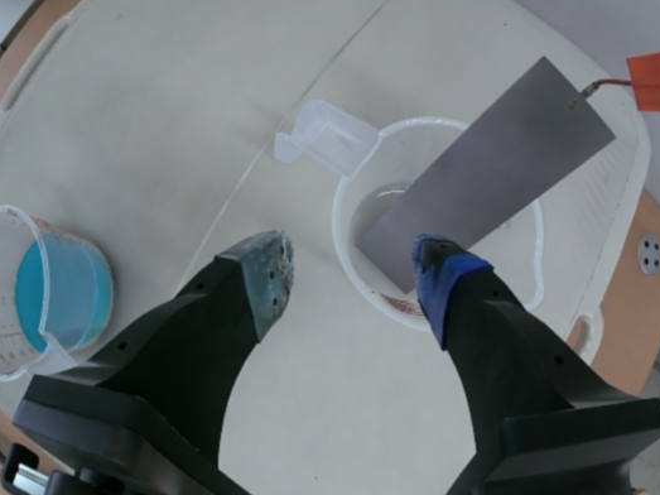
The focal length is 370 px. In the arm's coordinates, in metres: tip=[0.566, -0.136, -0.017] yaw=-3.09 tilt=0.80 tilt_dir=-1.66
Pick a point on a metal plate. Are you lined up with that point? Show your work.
Metal plate: at (465, 187)
Going straight down, the gripper lands at: (345, 248)
Offset right in the image ≈ 0.054 m
Offset up in the image ≈ 0.030 m
Image right, in the arm's axes = (cos(yaw), sin(yaw)) = (cos(-3.09), sin(-3.09)) = (-0.999, -0.052)
Image up, in the arm's axes = (-sin(yaw), cos(yaw)) = (0.052, -0.999)
Move = offset right × image right + offset up × image up = 0.054 × (-0.999, -0.052) + 0.030 × (0.052, -0.999) = (-0.052, -0.033) m
Target = tip + move = (0.566, -0.136) + (-0.052, -0.033) = (0.514, -0.169) m
Distance to move = √((-0.052)² + (-0.033)²) = 0.062 m
Lined up (within 0.02 m)? 0.062 ≥ 0.02, so no
